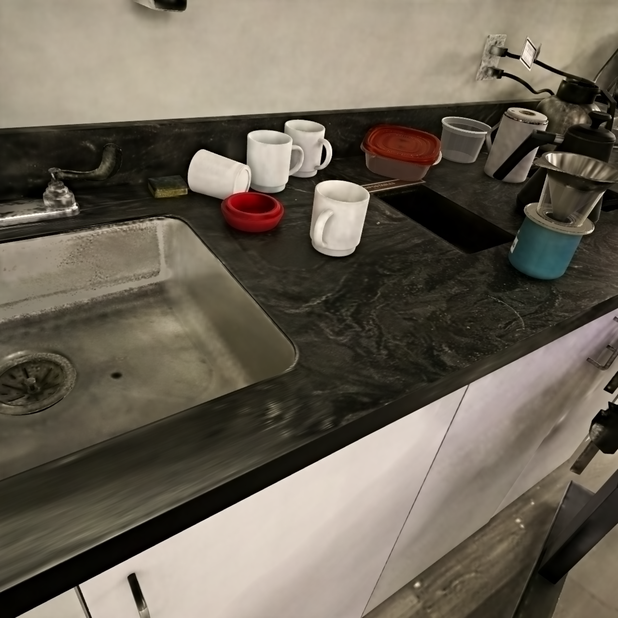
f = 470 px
- the white mug @ (276, 149) vs the metal filter cone @ (559, 171) nearer: The metal filter cone
- nearer the camera, the black gooseneck kettle @ (583, 145) or the container @ (419, 172): The black gooseneck kettle
- the white cup @ (215, 169) depth: 76.3 cm
- closest between the tap handle @ (112, 163) and pixel (169, 446): Pixel (169, 446)
- pixel (439, 395)-to-pixel (102, 206) depth gap: 19.7 cm
- d(the black gooseneck kettle @ (583, 145), the white mug @ (276, 149)): 52.8 cm
- depth to pixel (551, 474): 148.6 cm
- distance from camera to pixel (189, 382): 66.6 cm
